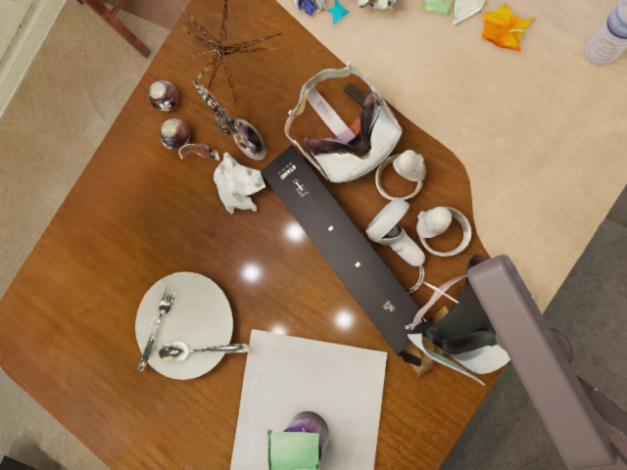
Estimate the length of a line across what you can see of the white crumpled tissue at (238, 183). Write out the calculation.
Physical span: about 10.4 cm
Edge pixels: (225, 207), (248, 167)
Span in pixels = sqrt((248 - 225)^2 + (207 - 167)^2) = 46 px
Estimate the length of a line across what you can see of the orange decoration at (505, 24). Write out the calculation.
Physical span: about 7.7 cm
Edge pixels: (496, 45), (511, 11)
Span in pixels = sqrt((511 - 496)^2 + (45 - 11)^2) = 37 px
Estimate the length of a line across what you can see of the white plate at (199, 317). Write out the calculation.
Physical span: about 22.0 cm
Edge pixels: (160, 372), (207, 278)
Span in pixels = sqrt((207 - 160)^2 + (372 - 278)^2) = 105 px
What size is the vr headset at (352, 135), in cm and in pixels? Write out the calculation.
Physical span: about 21.7 cm
Edge pixels: (304, 83), (379, 164)
Span in pixels = sqrt((379 - 304)^2 + (164 - 83)^2) = 110 px
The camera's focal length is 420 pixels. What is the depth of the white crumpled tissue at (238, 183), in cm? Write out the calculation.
Depth = focal length * physical span / span in pixels = 420 * 10.4 / 46 = 95.0 cm
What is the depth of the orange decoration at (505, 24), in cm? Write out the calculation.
Depth = focal length * physical span / span in pixels = 420 * 7.7 / 37 = 87.4 cm
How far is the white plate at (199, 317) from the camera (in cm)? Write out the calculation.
Depth = focal length * physical span / span in pixels = 420 * 22.0 / 105 = 88.0 cm
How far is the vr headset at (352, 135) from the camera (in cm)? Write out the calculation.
Depth = focal length * physical span / span in pixels = 420 * 21.7 / 110 = 82.9 cm
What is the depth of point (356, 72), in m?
0.810
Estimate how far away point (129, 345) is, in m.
0.919
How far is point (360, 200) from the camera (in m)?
0.859
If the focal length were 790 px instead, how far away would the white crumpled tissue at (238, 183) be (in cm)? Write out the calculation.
Depth = focal length * physical span / span in pixels = 790 * 10.4 / 46 = 178.6 cm
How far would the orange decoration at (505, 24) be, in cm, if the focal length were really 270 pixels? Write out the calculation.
Depth = focal length * physical span / span in pixels = 270 * 7.7 / 37 = 56.2 cm
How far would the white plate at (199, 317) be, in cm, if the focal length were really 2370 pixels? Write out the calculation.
Depth = focal length * physical span / span in pixels = 2370 * 22.0 / 105 = 496.6 cm
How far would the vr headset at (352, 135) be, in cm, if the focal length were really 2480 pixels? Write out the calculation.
Depth = focal length * physical span / span in pixels = 2480 * 21.7 / 110 = 489.2 cm
